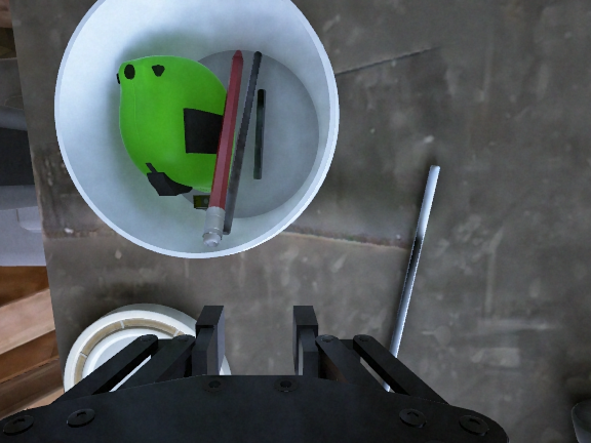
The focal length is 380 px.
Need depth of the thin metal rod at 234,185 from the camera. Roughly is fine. 0.18 m.
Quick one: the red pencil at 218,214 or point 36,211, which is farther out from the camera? Point 36,211.
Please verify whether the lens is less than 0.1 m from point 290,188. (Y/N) N.
